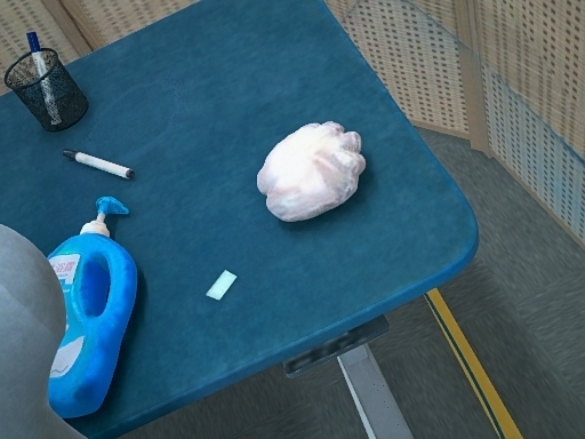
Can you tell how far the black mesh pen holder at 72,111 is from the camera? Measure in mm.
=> 1077 mm
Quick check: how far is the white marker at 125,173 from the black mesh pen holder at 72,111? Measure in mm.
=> 222 mm
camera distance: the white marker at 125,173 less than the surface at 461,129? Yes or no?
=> yes
